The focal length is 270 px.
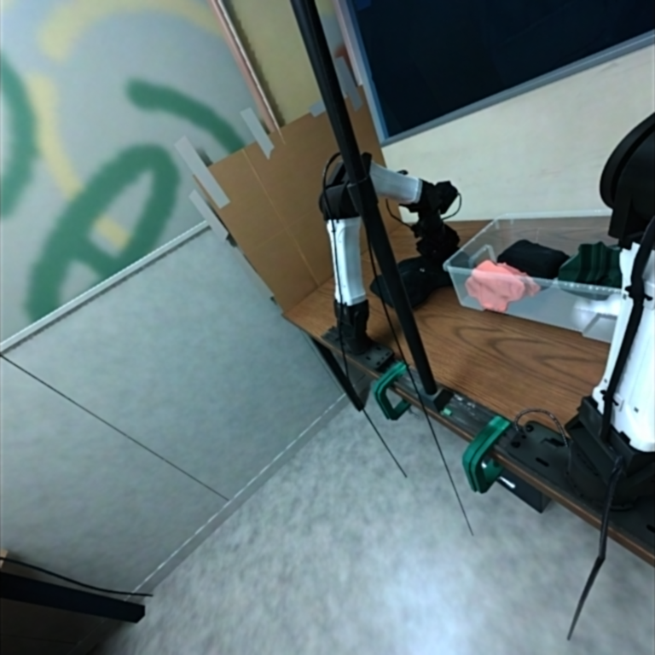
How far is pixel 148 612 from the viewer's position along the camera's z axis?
1.23m

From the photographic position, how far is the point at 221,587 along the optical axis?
3.870 feet

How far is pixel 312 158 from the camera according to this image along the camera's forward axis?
108.7 centimetres

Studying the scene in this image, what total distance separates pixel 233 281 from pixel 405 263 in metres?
0.67

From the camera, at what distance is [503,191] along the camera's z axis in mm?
953

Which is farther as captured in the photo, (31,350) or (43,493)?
(43,493)

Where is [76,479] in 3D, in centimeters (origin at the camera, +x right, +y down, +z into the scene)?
(-92.8, 56.3, 100.0)

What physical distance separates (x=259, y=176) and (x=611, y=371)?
43.11 inches

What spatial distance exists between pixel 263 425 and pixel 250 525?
0.49 metres

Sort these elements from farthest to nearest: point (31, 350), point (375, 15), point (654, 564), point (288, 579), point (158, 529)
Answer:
point (158, 529) → point (288, 579) → point (375, 15) → point (31, 350) → point (654, 564)

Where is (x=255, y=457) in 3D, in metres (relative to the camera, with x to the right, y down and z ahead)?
(-0.372, 0.671, 1.395)

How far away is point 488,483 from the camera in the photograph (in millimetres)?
503

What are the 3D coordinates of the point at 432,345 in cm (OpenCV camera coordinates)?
(27.2, 4.7, 69.8)

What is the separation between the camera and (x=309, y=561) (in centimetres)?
110.9

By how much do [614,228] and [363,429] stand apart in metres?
1.41

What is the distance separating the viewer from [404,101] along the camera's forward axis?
105.2 cm

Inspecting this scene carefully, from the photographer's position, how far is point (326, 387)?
4.951 feet

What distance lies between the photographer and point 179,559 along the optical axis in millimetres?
1327

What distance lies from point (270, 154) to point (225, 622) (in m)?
1.83

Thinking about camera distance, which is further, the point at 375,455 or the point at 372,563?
the point at 375,455

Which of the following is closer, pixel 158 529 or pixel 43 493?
pixel 43 493

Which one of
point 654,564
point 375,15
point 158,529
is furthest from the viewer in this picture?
point 158,529

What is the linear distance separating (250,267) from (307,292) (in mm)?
282
